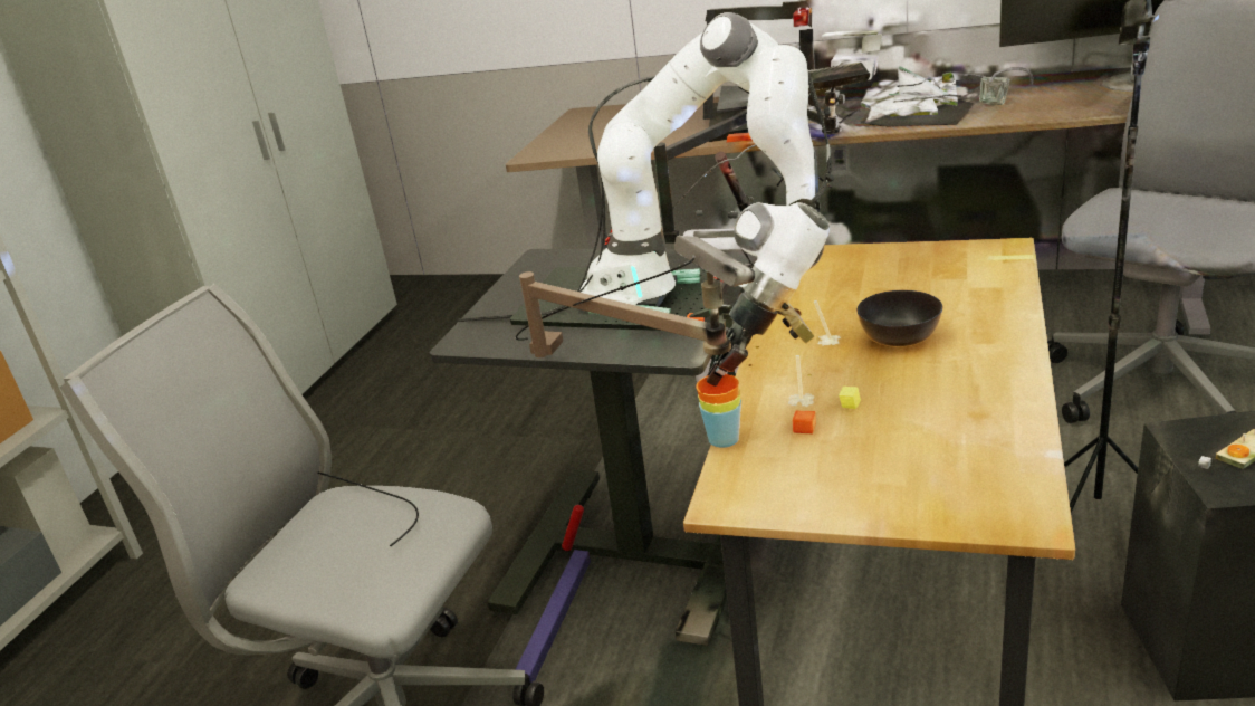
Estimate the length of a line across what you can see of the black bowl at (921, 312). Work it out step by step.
True size ≈ 15.7 cm
Opposite edges: (858, 318), (939, 318)
Apparent size = 939 − 858 = 81 px
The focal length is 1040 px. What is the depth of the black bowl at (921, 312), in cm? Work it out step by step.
Depth = focal length × true size / apparent size = 1040 × 15.7 / 81 = 201.6 cm
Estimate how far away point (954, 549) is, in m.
1.623
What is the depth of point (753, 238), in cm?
186.2
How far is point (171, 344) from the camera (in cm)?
219.1
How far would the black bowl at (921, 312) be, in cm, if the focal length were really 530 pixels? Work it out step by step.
Depth = focal length × true size / apparent size = 530 × 15.7 / 81 = 102.7 cm
